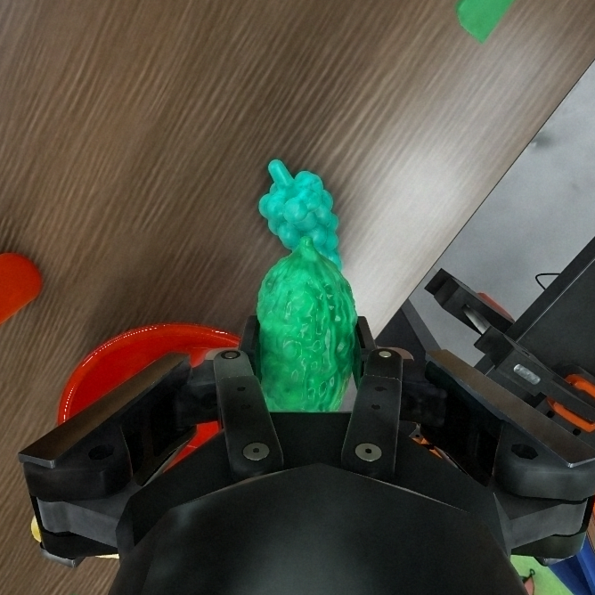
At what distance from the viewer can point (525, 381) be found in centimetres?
26.6

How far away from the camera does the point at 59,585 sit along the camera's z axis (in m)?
0.400

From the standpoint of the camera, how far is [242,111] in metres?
0.264

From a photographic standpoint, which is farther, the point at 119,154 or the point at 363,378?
the point at 119,154

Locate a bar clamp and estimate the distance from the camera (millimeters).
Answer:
(517, 366), 262 millimeters

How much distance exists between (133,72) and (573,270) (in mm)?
300

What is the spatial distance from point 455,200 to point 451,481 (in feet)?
0.698

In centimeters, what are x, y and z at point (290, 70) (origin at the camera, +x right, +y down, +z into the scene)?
(-0.4, -13.0, 25.6)

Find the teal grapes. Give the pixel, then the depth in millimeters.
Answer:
[289, 215], 237 millimeters

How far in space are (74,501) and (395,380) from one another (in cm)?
8.8

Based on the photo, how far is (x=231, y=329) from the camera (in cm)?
31.2

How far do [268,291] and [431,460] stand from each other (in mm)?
89

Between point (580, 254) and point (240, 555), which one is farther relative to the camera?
point (580, 254)

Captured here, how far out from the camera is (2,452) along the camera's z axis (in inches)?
13.86

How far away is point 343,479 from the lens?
67 millimetres

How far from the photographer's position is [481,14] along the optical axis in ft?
0.801

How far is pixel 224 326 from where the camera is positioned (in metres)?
0.312

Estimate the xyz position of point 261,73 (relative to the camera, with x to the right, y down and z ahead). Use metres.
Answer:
(-0.021, -0.129, 0.257)
